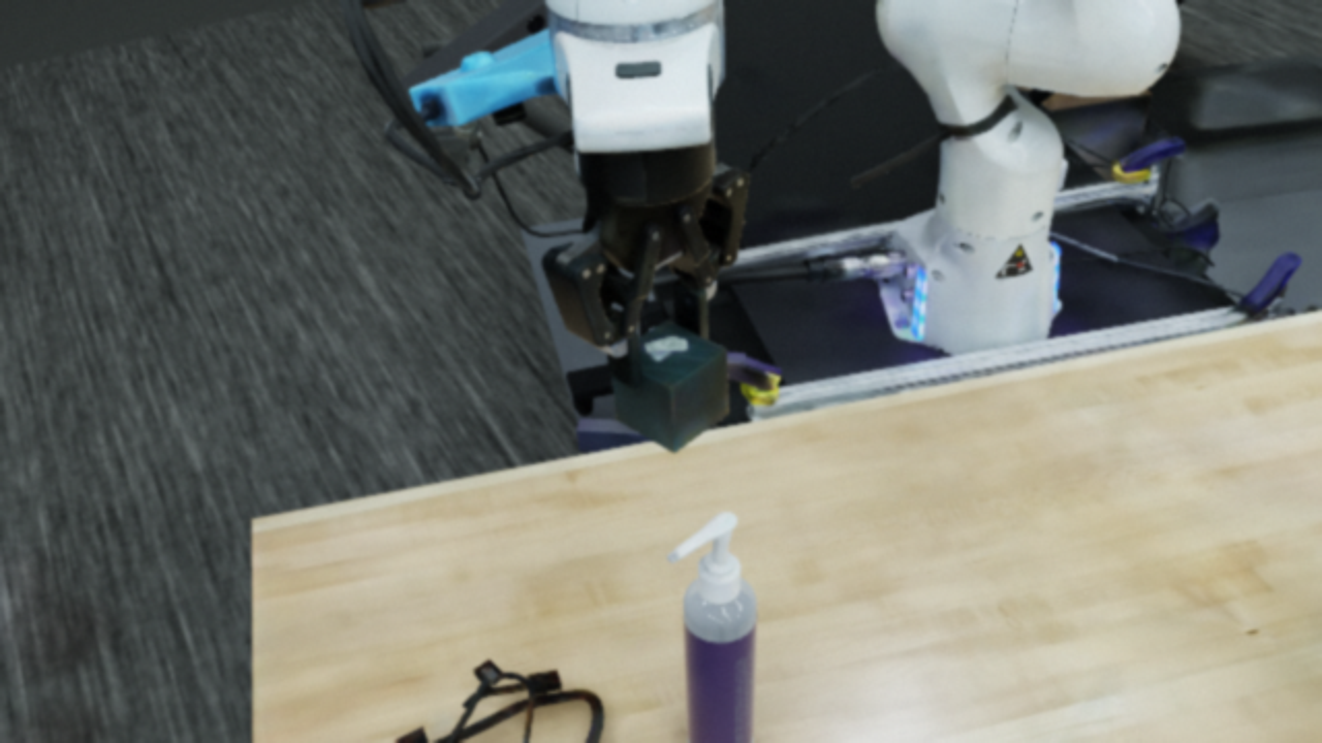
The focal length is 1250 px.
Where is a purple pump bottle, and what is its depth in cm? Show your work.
Position in the image: (732, 626)
Edges: (684, 660), (755, 660)
Size in the image = 755 - 684 = 71 px
Real size: about 4.6 cm
Depth = focal length * real size / size in the image = 1250 * 4.6 / 71 = 81.0 cm
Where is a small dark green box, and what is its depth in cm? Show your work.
Position in the image: (678, 407)
Edges: (646, 437), (703, 338)
Size in the image = sqrt((703 - 646)^2 + (437 - 338)^2) = 114 px
Real size: about 6.9 cm
Depth = focal length * real size / size in the image = 1250 * 6.9 / 114 = 75.7 cm
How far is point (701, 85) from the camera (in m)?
0.570
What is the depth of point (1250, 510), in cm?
103.3
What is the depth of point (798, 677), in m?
0.914
